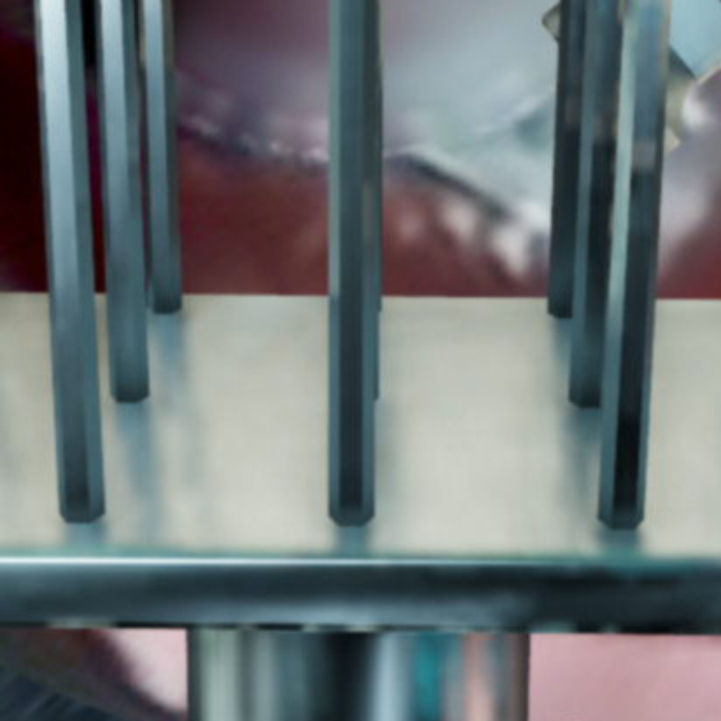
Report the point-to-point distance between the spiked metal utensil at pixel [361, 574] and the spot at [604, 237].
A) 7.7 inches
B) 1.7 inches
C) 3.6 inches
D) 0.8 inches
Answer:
D
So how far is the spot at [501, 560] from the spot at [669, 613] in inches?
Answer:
0.3 inches
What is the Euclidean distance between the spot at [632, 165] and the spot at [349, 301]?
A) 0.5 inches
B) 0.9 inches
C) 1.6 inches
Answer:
A
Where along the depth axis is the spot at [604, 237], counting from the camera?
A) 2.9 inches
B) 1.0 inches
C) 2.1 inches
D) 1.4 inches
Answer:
A
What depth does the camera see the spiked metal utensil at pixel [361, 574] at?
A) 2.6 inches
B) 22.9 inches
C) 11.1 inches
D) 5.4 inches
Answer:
A
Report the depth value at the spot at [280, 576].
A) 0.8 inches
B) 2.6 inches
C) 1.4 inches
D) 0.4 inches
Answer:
B
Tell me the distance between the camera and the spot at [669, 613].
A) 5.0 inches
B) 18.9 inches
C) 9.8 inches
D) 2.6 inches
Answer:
D
